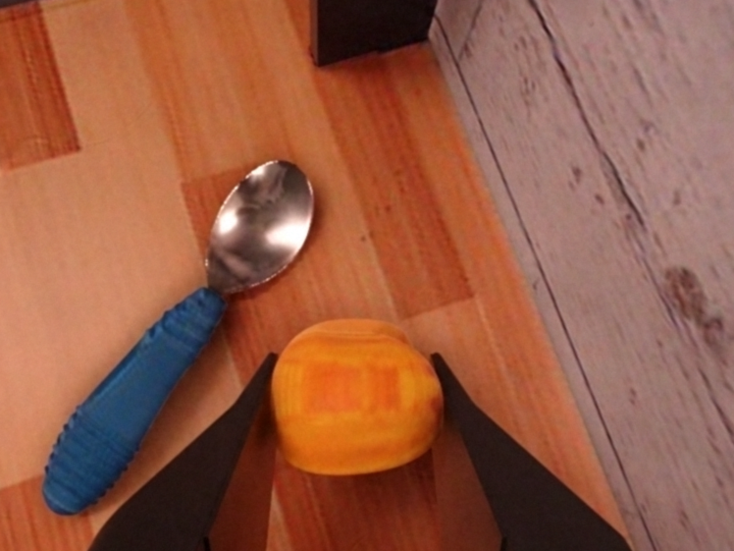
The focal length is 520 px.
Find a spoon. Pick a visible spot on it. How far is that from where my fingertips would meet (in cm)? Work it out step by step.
Where the fingertips would meet: at (355, 370), depth: about 15.8 cm
Spoon: at (134, 387), depth: about 16.1 cm
Ahead = object depth - fingertip depth = 16.1 - 15.8 = 0.3 cm
Right of the fingertips: about -6.8 cm
Down from the fingertips: about 0.6 cm
Distance = sqrt(ahead^2 + right^2 + down^2) = sqrt(0.3^2 + (-6.8)^2 + 0.6^2) = 6.8 cm
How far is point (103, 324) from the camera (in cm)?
18.4
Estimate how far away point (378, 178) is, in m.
0.199
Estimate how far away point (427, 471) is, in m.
0.180
